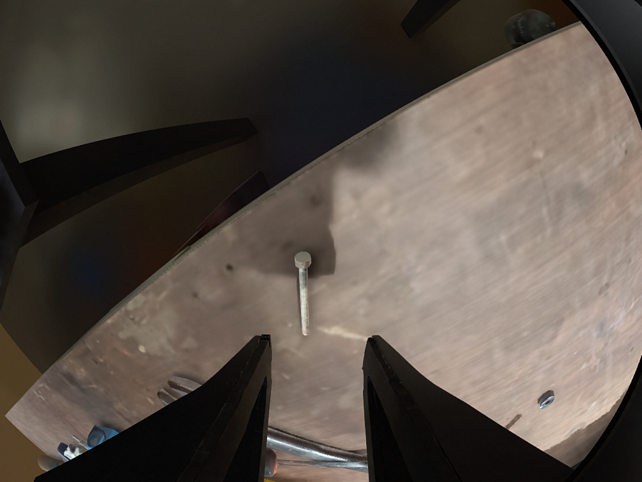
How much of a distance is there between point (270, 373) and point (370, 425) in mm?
37

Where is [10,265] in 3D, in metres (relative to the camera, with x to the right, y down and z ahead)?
(-0.238, 0.019, 0.136)

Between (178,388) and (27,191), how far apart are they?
0.155 metres

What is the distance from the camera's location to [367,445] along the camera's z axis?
0.077m

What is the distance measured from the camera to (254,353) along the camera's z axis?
7.8cm

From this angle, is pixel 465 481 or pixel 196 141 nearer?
pixel 465 481

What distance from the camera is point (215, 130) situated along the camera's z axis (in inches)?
23.27

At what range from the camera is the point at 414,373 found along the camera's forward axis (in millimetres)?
65

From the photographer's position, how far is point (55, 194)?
0.634 ft

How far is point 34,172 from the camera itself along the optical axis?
175 millimetres

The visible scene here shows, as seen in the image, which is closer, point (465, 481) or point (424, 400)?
point (465, 481)

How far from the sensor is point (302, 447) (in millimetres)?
179

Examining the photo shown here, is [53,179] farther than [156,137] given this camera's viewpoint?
No

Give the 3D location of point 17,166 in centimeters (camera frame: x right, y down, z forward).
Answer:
(-18.2, -4.5, 10.6)

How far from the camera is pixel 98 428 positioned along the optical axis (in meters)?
0.218

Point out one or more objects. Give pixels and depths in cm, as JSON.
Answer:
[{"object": "screwdriver", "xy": [270, 468], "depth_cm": 17.4}, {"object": "bolt", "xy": [304, 262], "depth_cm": 11.5}]
